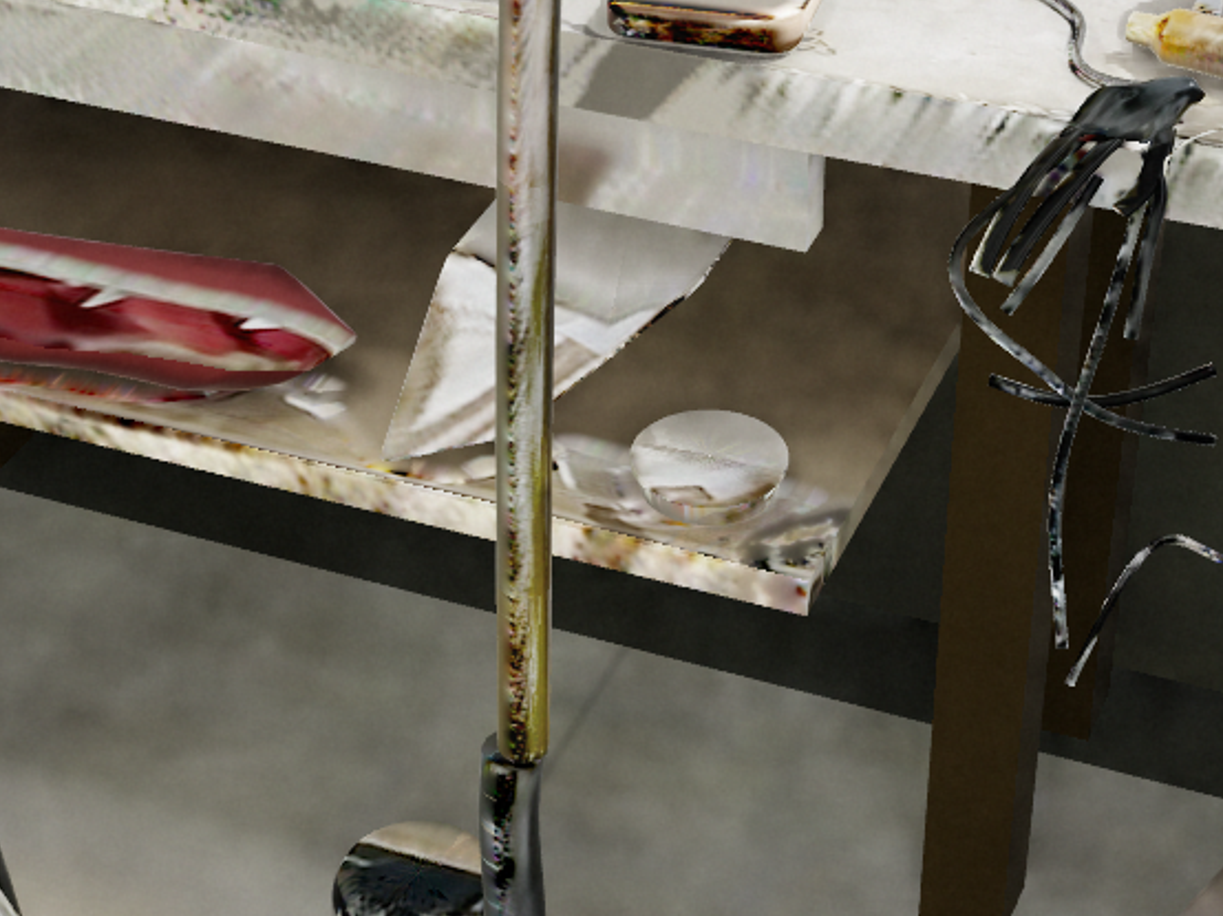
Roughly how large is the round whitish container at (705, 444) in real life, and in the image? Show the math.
Physical size ~ 6.1 cm
Edges: (631, 467), (788, 467)
Size in pixels = 788 - 631 = 157 px
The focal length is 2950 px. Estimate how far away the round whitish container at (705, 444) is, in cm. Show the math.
Distance from the camera = focal length * physical size / size in pixels = 2950 * 6.1 / 157 = 114.6 cm
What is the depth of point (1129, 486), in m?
1.49
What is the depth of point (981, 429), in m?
1.28
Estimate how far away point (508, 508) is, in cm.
104.5
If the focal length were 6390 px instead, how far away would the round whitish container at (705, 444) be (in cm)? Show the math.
Distance from the camera = focal length * physical size / size in pixels = 6390 * 6.1 / 157 = 248.3 cm
